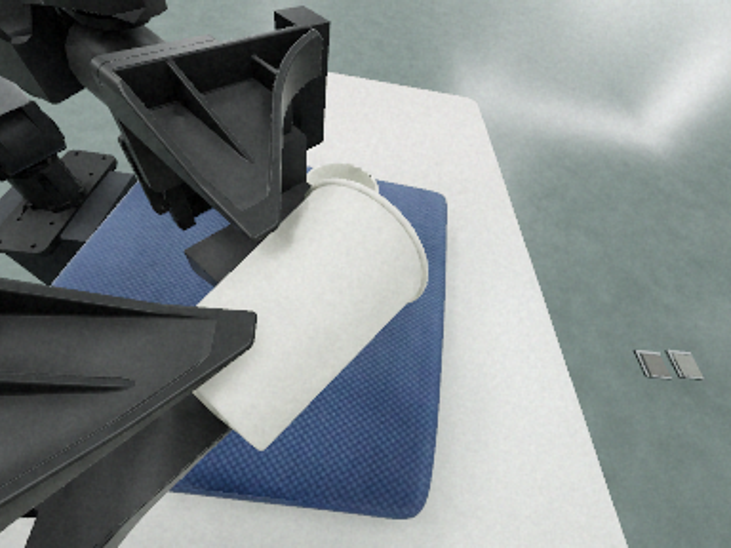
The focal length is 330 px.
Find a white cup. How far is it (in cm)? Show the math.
Location: (309, 305)
Opposite edges: (203, 403), (397, 209)
Size in the image = sqrt((397 - 203)^2 + (403 - 209)^2) = 274 px
Actual size: about 9.9 cm
Distance = focal length * actual size / size in the image = 330 * 9.9 / 274 = 11.9 cm
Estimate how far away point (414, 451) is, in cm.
30.8
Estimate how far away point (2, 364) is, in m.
0.084
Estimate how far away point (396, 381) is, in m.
0.341
